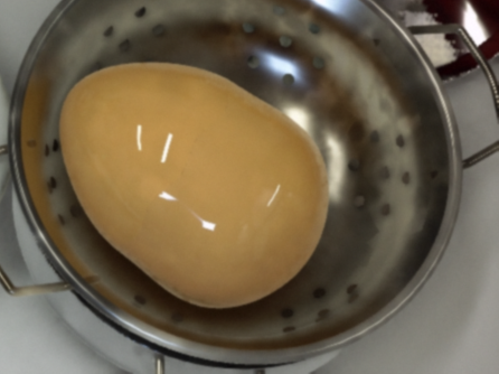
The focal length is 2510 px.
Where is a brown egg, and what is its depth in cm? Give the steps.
Position in the image: (167, 158)
Endpoints: (67, 96), (309, 258)
Size in pixels = √((309 - 67)² + (258 - 96)²) = 291 px
Real size ≈ 6.2 cm
Depth = focal length × real size / size in pixels = 2510 × 6.2 / 291 = 53.5 cm
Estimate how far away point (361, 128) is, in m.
0.574
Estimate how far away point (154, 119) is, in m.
0.526
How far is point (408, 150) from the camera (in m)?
0.561
